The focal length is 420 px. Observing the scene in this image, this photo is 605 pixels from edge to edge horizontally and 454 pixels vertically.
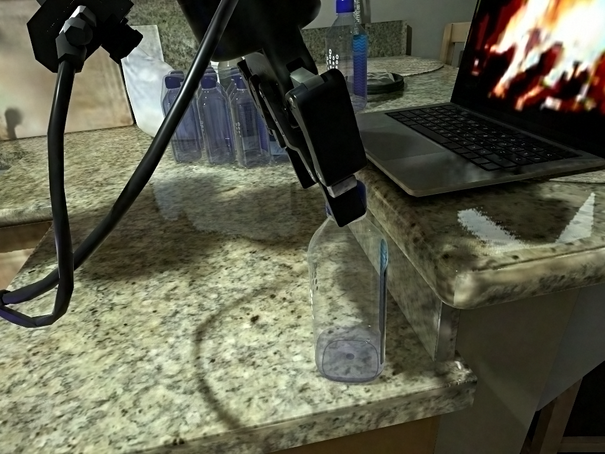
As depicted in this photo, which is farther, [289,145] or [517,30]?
[517,30]

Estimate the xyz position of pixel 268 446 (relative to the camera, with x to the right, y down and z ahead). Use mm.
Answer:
(-29, 188, 358)

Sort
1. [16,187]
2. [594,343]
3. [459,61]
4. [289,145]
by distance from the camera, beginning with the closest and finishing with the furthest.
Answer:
[289,145] → [594,343] → [16,187] → [459,61]

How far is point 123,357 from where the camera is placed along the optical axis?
42.2 cm

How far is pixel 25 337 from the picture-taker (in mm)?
460

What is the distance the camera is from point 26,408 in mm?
375

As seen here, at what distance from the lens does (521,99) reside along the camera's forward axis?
21.64 inches

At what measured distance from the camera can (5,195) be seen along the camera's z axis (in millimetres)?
846

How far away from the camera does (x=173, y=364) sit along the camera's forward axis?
0.409 meters

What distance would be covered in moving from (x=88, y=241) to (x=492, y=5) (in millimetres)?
663

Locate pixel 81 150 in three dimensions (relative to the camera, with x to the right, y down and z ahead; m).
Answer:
(-0.576, -0.199, 1.093)

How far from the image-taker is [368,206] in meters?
0.481

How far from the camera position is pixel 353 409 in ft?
1.170

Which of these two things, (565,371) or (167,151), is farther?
(167,151)

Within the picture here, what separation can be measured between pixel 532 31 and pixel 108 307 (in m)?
0.626

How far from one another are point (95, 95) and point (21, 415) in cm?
109.0

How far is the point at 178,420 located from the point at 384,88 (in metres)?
0.739

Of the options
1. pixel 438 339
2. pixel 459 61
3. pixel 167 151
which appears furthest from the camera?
pixel 459 61

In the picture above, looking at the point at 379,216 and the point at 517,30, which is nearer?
the point at 379,216

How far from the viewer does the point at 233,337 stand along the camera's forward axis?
43.7 centimetres

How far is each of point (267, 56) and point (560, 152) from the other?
1.268ft

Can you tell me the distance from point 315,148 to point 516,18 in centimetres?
50.3

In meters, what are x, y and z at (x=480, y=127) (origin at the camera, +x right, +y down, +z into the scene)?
(0.242, -0.135, 0.570)
